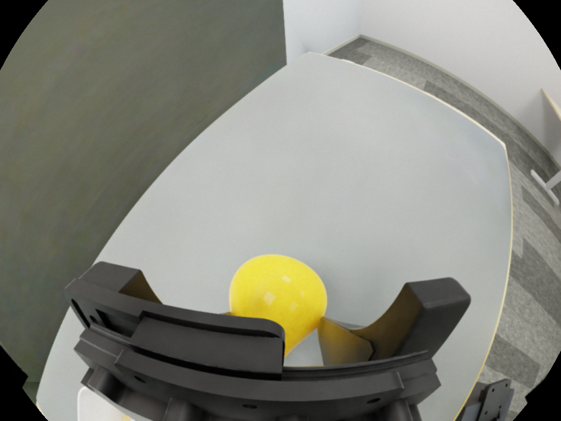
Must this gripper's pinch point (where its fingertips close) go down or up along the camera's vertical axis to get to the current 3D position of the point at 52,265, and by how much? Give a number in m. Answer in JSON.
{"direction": "down", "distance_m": 0.054}

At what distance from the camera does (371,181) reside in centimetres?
29.3

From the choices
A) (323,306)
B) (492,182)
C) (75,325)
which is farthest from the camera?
(492,182)

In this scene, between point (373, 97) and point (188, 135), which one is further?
point (188, 135)

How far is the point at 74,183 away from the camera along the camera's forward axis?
1.028 ft

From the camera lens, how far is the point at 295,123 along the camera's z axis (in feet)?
1.157

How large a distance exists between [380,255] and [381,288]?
42 millimetres

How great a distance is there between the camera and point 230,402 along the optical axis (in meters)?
0.023

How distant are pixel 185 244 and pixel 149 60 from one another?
40.5 cm

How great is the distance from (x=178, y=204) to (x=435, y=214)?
382 mm

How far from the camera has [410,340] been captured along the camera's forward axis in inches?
1.70

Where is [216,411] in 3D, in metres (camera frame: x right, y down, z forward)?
(-0.012, 0.037, 0.026)

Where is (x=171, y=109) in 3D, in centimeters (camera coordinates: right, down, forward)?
(-27.6, -25.7, 46.0)

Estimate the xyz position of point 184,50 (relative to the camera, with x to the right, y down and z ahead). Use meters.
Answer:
(-0.230, -0.382, 0.382)

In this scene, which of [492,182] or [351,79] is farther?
[351,79]

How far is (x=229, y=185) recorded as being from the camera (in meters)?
0.304

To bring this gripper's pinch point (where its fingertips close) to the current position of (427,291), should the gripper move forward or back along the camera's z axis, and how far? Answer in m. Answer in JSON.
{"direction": "back", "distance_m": 0.102}

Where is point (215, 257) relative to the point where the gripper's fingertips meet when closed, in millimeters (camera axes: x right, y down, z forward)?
(-76, -21, 112)

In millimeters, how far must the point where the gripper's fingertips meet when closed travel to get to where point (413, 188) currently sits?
272

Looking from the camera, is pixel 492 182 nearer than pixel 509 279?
Yes

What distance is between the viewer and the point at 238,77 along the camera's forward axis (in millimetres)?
584

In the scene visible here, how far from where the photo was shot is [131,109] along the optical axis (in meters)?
0.362

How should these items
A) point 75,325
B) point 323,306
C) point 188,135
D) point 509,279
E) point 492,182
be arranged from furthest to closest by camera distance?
point 509,279
point 188,135
point 492,182
point 75,325
point 323,306

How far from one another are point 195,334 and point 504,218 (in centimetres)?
47.9

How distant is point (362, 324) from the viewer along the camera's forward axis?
0.691ft

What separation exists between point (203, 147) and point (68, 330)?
424 mm

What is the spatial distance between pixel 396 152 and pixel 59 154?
63.3 cm
